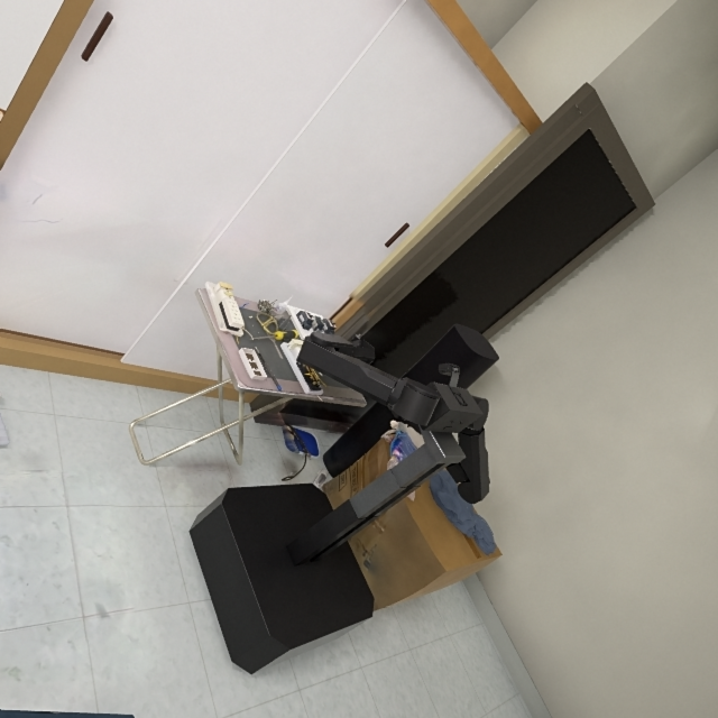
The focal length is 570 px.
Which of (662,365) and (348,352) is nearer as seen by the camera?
(348,352)

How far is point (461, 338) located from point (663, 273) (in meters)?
1.203

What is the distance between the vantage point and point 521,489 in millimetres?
3254

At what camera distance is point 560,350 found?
326.0 cm

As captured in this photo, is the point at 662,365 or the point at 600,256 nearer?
the point at 662,365

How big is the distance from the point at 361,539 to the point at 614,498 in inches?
53.44

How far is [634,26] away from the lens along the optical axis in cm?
213.0

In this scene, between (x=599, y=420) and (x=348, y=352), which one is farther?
(x=599, y=420)

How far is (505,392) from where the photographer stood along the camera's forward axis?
11.216ft

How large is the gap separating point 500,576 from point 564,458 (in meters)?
0.770

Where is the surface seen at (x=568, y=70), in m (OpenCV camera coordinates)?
(0.835, -1.152, 2.263)

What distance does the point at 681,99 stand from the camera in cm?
250.6

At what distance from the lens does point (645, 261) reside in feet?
10.052

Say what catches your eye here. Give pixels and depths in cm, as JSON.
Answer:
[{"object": "white power socket board", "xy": [221, 295], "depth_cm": 200.9}, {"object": "blue rounded slab", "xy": [313, 450], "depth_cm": 309.4}]

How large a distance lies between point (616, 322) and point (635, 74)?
129.1cm

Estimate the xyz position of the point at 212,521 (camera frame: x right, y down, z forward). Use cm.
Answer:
(-53.5, 59.3, 207.4)

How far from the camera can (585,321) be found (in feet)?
10.513

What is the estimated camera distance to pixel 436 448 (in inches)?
72.16
